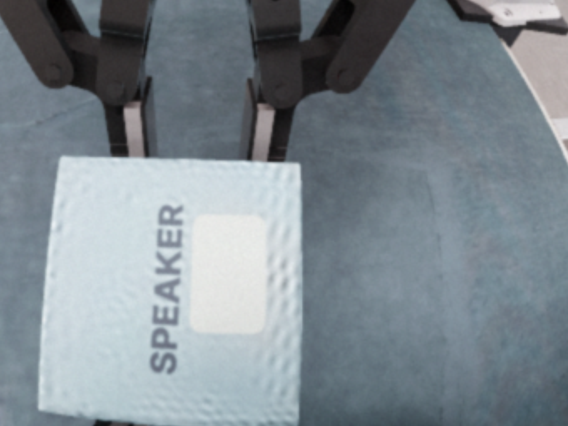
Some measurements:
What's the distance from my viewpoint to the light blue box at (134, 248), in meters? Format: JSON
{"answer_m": 0.107}
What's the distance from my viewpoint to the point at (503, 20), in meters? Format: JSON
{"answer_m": 0.418}
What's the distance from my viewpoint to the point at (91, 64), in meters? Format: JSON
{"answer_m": 0.110}
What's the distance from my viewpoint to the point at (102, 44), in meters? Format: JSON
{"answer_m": 0.102}
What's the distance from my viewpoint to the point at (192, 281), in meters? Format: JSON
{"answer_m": 0.107}
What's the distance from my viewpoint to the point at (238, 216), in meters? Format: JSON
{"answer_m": 0.114}
